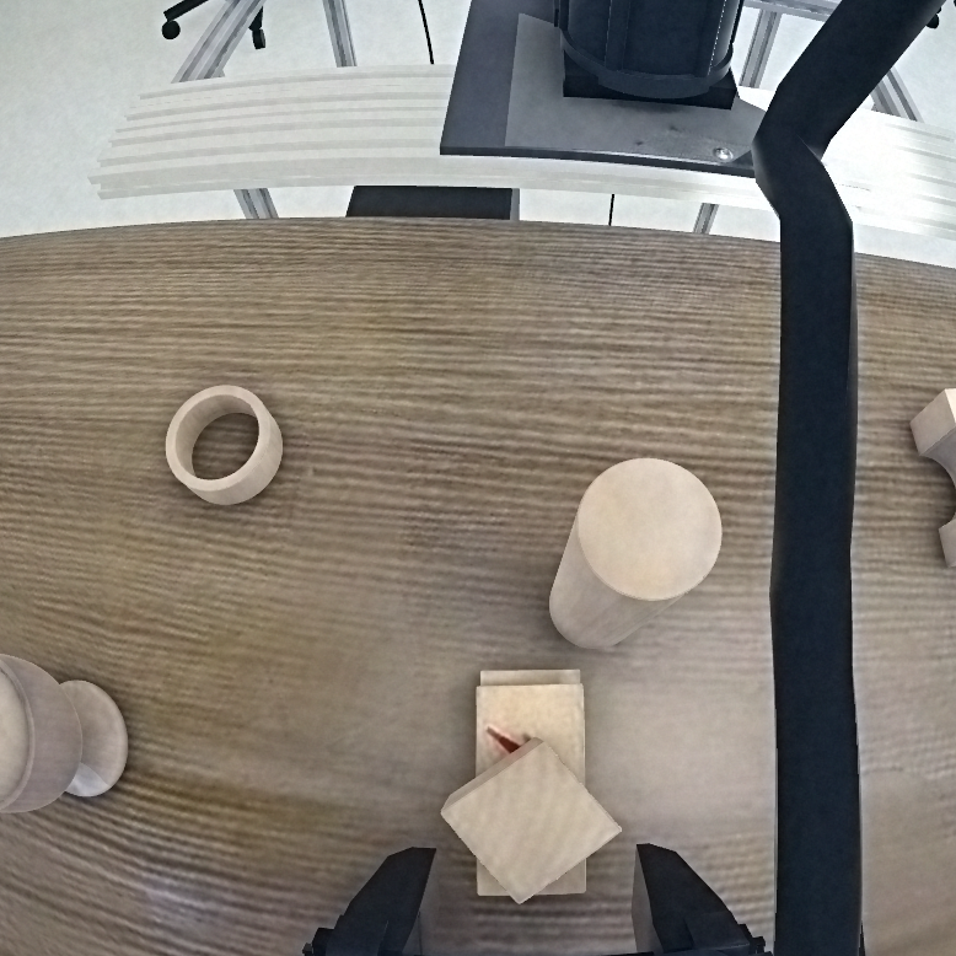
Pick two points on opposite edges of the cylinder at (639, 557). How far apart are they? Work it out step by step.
Actual size ≈ 2.9 cm
Opposite edges: (569, 535), (703, 579)
Size in pixels = √((703 - 569)² + (579 - 535)²) = 141 px
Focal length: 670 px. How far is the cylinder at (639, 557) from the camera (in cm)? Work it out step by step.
Depth = focal length · actual size / size in pixels = 670 · 2.9 / 141 = 13.8 cm
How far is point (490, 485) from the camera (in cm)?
22.8
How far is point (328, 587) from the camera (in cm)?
21.2
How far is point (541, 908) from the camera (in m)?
0.166
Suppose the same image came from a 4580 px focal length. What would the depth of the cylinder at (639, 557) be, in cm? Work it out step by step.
Depth = focal length · actual size / size in pixels = 4580 · 2.9 / 141 = 94.2 cm
